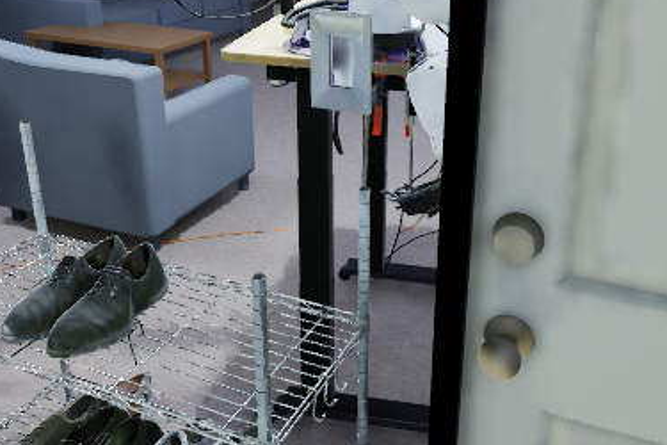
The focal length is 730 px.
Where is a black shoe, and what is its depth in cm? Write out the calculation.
Location: (105, 301)
Edges: (81, 355), (160, 260)
Apparent span = sqrt((160 - 81)^2 + (355 - 260)^2) = 124 px
Physical span ≈ 26.2 cm
Depth = focal length * physical span / apparent span = 730 * 26.2 / 124 = 154.2 cm
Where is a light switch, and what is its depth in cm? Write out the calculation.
Location: (353, 59)
Edges: (339, 110), (341, 11)
Apparent span = sqrt((341 - 339)^2 + (110 - 11)^2) = 99 px
Physical span ≈ 12.3 cm
Depth = focal length * physical span / apparent span = 730 * 12.3 / 99 = 90.7 cm
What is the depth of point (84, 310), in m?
1.395
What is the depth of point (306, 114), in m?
1.716
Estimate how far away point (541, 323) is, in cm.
88.2
